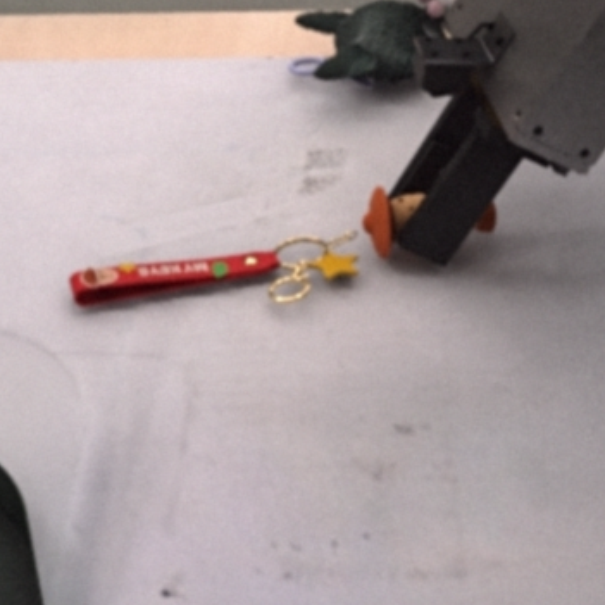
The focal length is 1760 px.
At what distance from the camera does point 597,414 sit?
808 mm

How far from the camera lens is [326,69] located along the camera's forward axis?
3.403 ft

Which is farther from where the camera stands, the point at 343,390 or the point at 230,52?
the point at 230,52

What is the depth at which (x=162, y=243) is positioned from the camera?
941mm

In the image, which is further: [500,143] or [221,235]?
[221,235]

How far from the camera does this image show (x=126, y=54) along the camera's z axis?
1181 millimetres

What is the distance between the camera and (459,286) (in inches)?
35.33

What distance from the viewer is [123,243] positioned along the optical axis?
3.093ft

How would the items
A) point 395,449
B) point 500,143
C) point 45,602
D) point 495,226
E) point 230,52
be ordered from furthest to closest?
point 230,52 → point 495,226 → point 500,143 → point 395,449 → point 45,602

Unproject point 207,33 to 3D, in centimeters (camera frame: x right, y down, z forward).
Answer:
(-6.5, -18.5, 120.4)

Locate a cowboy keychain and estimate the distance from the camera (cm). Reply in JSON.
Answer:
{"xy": [173, 273], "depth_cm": 89.7}

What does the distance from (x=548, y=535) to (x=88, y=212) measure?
35.1 centimetres

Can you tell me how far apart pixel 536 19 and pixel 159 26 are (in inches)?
17.21

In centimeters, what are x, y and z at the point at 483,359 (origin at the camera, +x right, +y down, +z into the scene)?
(8.6, 2.7, 84.5)

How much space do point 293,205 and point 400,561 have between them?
29.1 cm

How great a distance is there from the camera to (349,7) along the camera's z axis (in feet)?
8.759

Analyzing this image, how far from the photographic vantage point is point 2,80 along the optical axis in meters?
1.111

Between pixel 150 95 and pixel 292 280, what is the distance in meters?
0.243
